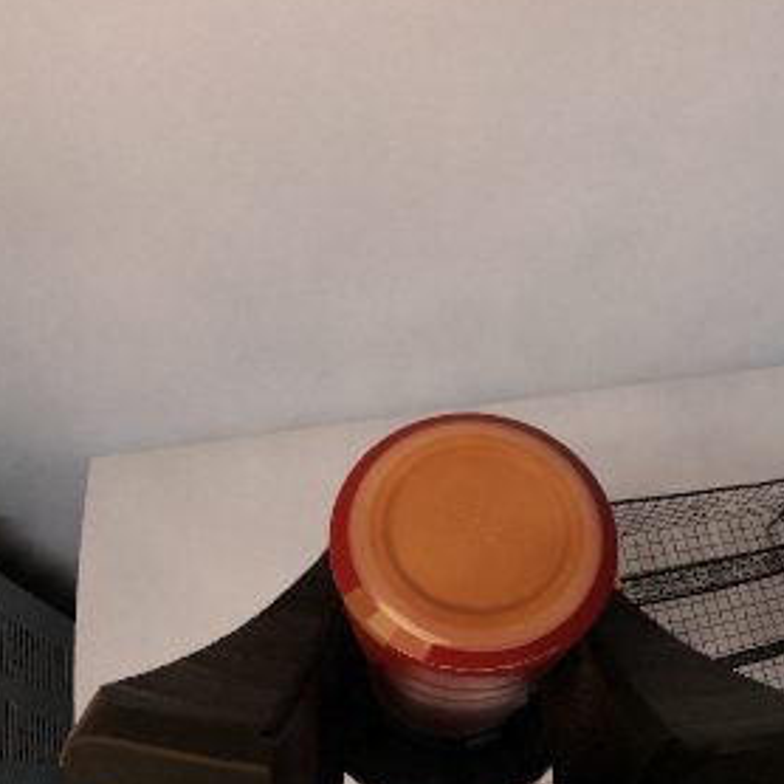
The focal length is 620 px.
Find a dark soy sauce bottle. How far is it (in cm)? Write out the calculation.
Pixel: (452, 571)
Edge pixels: (347, 613), (600, 613)
Size in pixels = 600 - 347 = 253 px
Real size ≈ 2.5 cm
Distance = focal length × real size / size in pixels = 620 × 2.5 / 253 = 6.1 cm
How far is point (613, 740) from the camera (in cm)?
6.3
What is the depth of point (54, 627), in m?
0.684
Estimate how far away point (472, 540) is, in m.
0.063
